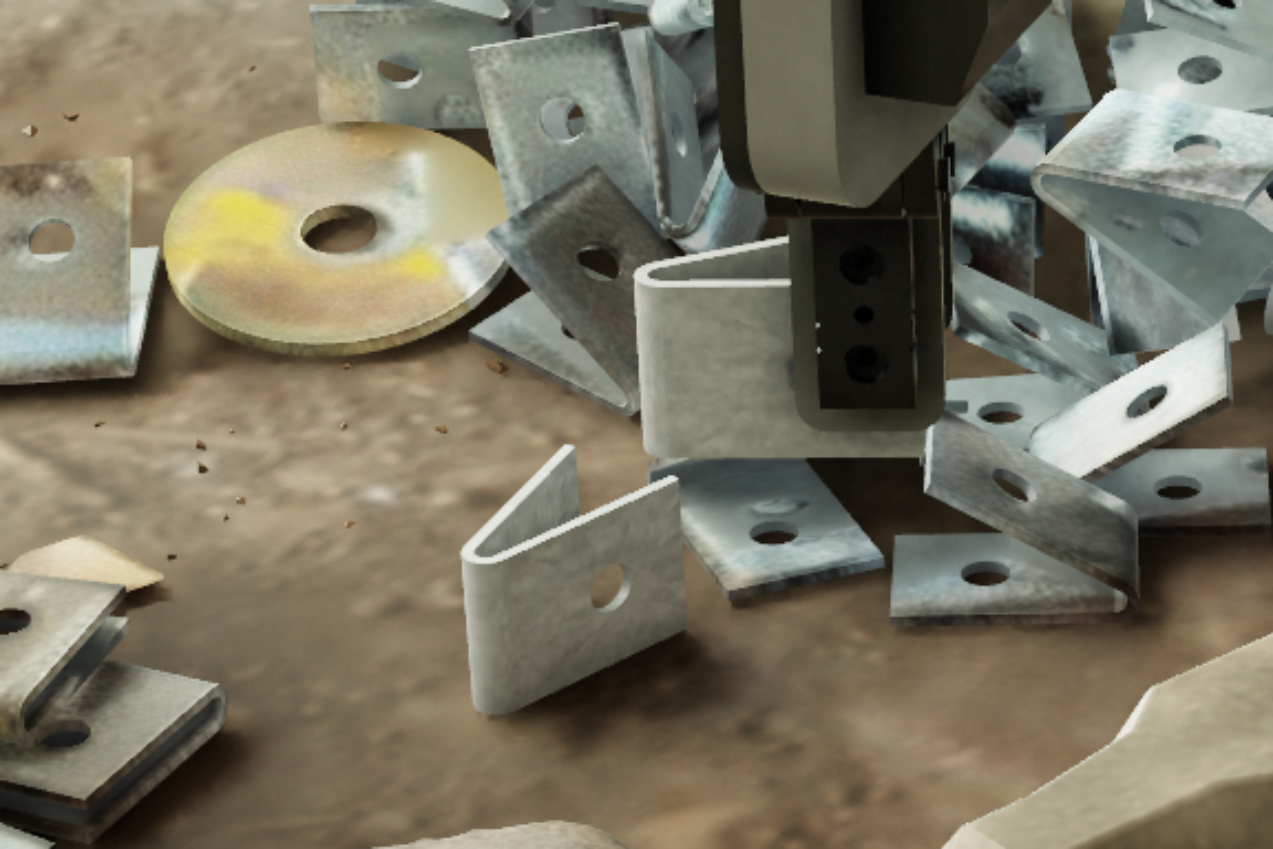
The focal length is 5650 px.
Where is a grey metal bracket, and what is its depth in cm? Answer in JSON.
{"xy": [516, 580], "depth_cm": 92.3}
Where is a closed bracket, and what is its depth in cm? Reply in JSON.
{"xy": [113, 710], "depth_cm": 91.8}
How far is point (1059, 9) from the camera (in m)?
1.083
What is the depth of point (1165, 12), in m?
1.042
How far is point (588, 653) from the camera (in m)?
0.941
